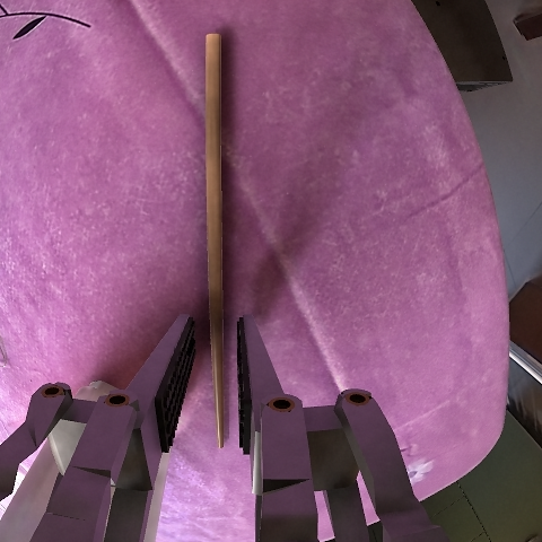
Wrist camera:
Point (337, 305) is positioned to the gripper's right.
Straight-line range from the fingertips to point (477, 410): 23cm.
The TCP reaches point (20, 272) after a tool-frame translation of 11cm to the left, 3cm up and 1cm forward.
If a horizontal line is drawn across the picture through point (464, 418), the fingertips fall above it.
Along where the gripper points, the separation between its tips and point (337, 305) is 1cm.
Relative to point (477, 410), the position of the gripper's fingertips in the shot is higher.
